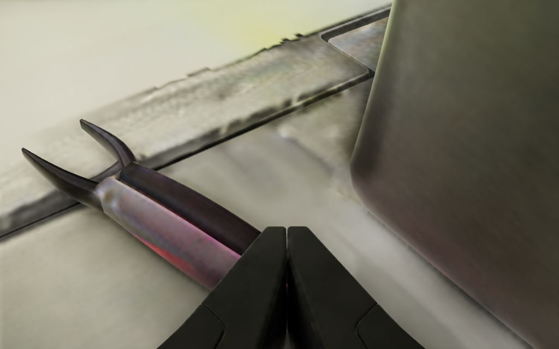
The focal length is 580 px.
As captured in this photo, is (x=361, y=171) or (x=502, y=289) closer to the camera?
(x=502, y=289)

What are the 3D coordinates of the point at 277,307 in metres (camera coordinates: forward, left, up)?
(0.094, 0.000, -0.021)

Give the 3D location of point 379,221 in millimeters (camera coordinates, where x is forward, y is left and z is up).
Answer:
(152, -26, -12)

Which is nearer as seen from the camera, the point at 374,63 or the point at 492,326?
the point at 492,326

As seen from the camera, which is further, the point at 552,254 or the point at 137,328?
the point at 137,328

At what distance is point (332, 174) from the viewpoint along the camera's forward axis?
0.543ft

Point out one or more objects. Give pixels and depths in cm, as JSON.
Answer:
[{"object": "thread snips", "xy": [155, 200], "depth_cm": 14.5}]

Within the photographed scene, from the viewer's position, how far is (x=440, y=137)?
12.0 cm

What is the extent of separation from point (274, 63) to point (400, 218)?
3.66 inches

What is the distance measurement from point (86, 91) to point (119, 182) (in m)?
0.063

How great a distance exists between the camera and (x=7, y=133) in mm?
179

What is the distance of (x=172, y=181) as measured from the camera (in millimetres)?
147

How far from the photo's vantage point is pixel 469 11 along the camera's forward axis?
10.3 cm

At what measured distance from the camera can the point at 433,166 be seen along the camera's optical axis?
0.407 ft

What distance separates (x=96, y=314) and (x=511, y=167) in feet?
0.306

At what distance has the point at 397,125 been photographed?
0.423ft

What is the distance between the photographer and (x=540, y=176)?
10.4cm
